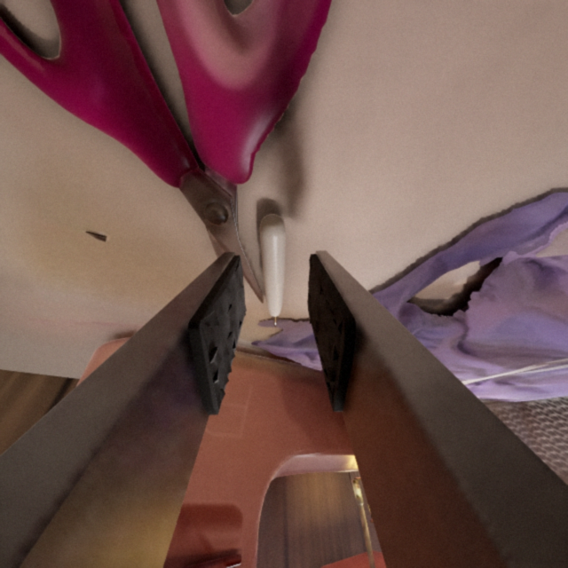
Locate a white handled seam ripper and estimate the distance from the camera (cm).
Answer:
[272,277], 10.2 cm

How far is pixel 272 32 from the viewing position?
0.047 meters

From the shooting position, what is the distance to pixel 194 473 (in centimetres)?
12.8

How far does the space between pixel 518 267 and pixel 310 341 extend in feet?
0.428

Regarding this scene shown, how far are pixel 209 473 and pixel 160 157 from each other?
16.9 centimetres

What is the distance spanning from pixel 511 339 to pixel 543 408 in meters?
0.376

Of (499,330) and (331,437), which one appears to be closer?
(499,330)

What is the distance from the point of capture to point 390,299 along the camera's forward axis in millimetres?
129

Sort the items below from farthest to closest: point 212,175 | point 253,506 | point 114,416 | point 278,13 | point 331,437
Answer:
point 331,437, point 253,506, point 212,175, point 278,13, point 114,416

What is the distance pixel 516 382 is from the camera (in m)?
0.242

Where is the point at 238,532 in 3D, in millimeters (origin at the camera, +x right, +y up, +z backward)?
(-27, -147, -126)

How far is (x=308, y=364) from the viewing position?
8.10 inches

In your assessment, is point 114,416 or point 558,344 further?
point 558,344

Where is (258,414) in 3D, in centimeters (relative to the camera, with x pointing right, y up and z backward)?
(-1.9, -9.9, -16.2)

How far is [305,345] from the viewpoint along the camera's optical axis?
17.8 centimetres

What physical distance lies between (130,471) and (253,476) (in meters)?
0.162

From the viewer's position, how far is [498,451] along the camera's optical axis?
0.058 feet

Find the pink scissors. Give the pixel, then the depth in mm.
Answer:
(254, 92), 53 mm

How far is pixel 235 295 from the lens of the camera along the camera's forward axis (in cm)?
6.4
